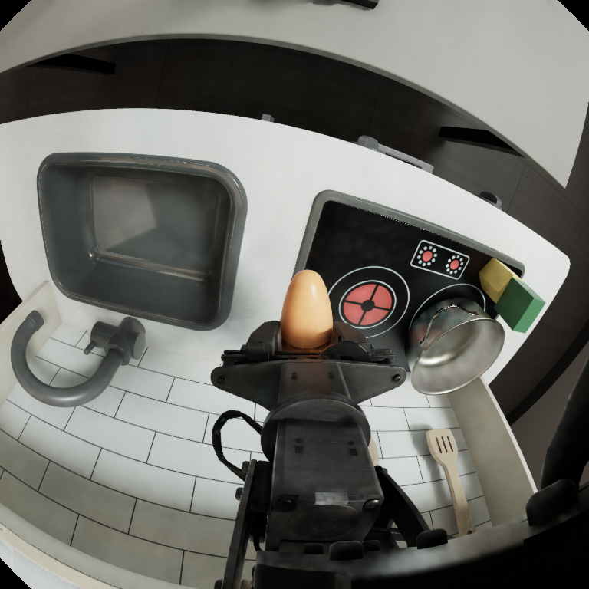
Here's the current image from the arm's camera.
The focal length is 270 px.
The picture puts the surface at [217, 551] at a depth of 6 inches.
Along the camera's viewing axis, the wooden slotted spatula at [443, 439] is 10 inches out.
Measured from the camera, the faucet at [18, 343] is 7 inches away.
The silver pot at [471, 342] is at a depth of 12 inches.
